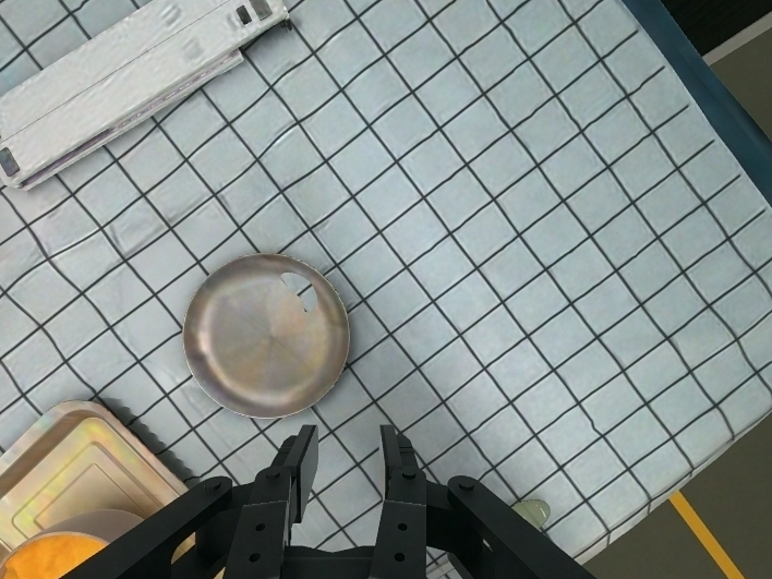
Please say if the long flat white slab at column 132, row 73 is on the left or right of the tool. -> left
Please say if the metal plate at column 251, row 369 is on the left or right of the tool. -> left
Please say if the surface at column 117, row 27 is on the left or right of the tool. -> left
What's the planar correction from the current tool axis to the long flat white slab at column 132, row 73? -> 6.9 inches to the left and 9.5 inches up
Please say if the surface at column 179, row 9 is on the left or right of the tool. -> left
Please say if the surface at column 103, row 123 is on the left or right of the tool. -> left
